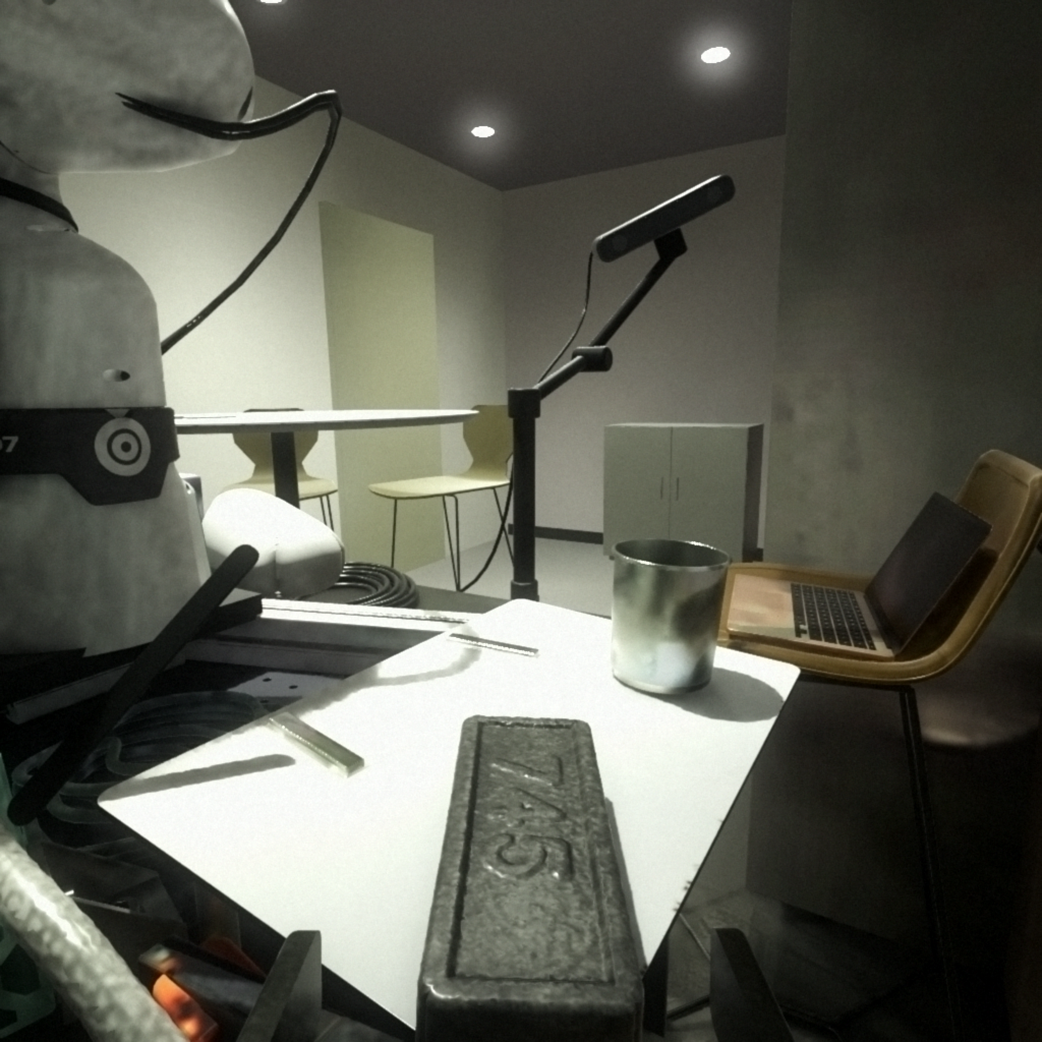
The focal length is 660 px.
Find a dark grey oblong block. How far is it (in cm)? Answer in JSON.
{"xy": [533, 791], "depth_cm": 21.4}
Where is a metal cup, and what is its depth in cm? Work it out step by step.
Pixel: (653, 609)
Opposite edges: (611, 615), (720, 617)
Apparent size = √((720 - 611)² + (617 - 615)²) = 109 px
Real size ≈ 5.6 cm
Distance = focal length · real size / apparent size = 660 · 5.6 / 109 = 33.9 cm
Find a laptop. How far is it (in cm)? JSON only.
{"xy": [866, 629], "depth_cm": 96.6}
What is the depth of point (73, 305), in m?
0.36
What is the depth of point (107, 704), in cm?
25.1
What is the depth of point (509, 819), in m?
0.20
